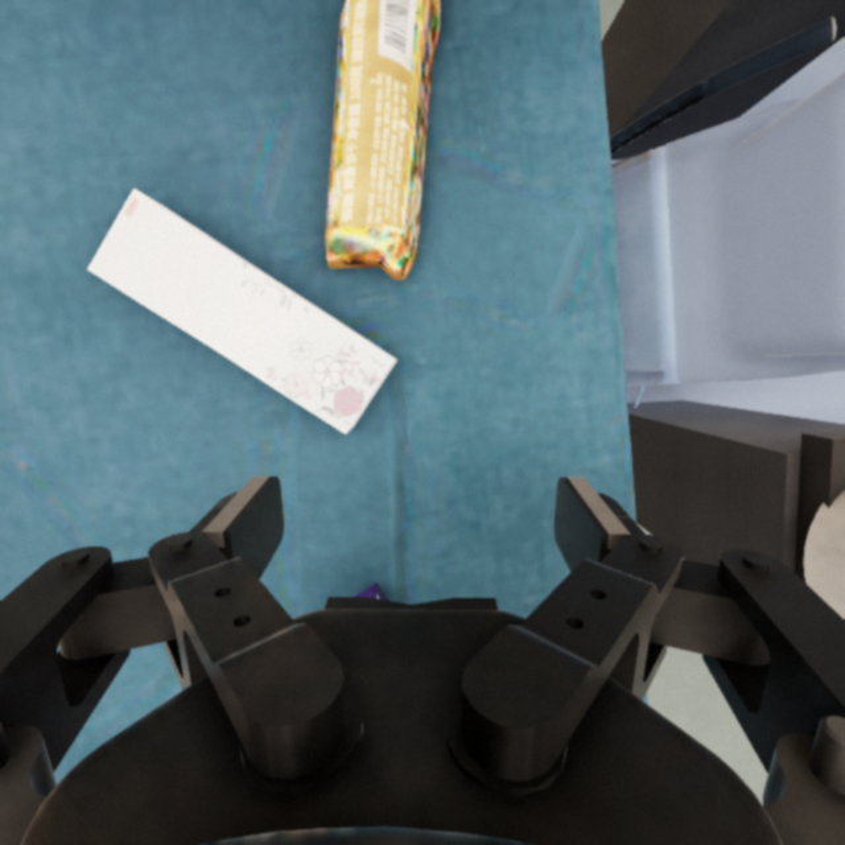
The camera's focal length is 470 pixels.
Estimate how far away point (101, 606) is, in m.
0.094
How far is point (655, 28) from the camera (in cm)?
50.0
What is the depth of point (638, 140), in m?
0.630
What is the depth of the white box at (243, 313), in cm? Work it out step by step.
Actual size ≈ 19.2 cm
Endpoints: (110, 228), (373, 396)
Size in the image = √((373 − 110)² + (396 − 228)²) = 312 px
Distance from the camera = focal length × actual size ÷ size in the image = 470 × 19.2 ÷ 312 = 28.9 cm
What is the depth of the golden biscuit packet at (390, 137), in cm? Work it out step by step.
Actual size ≈ 6.0 cm
Endpoints: (333, 132), (425, 140)
Size in the image = √((425 − 333)² + (140 − 132)²) = 92 px
Distance from the camera = focal length × actual size ÷ size in the image = 470 × 6.0 ÷ 92 = 30.7 cm
